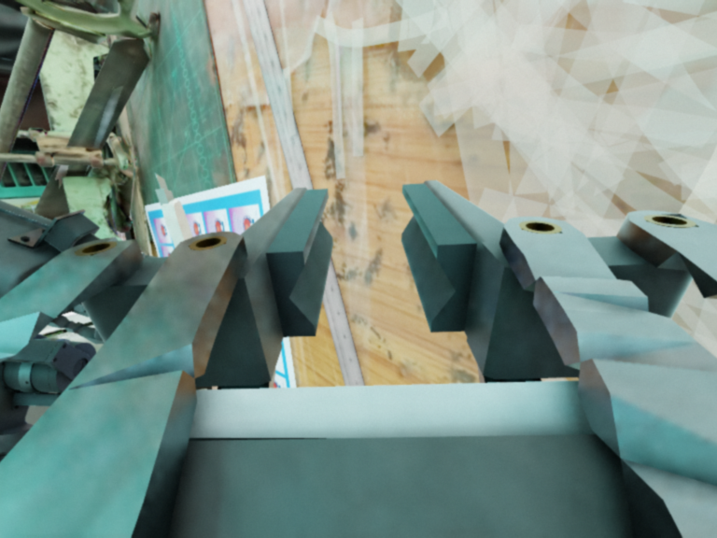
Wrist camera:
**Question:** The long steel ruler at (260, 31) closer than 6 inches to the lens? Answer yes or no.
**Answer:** No

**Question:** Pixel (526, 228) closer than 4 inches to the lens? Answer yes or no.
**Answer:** Yes

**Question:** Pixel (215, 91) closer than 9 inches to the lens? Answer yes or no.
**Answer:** No

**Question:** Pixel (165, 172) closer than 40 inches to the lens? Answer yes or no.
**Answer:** Yes

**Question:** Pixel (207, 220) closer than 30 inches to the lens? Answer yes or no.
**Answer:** Yes

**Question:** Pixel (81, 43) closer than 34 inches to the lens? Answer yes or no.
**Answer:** Yes

